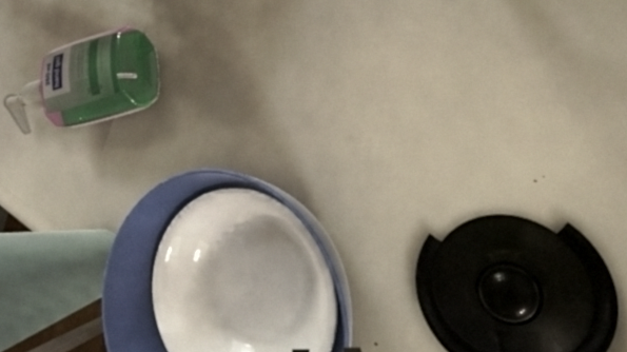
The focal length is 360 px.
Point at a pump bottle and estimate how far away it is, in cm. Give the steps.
Location: (90, 74)
Opposite edges: (70, 43), (92, 123)
Size in the image = √((92 - 70)² + (123 - 43)²) = 83 px
Actual size ≈ 7.0 cm
Distance = focal length × actual size / size in the image = 360 × 7.0 / 83 = 30.4 cm
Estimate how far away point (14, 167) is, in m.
0.389
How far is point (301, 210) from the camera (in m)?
0.204
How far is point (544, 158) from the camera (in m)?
0.209
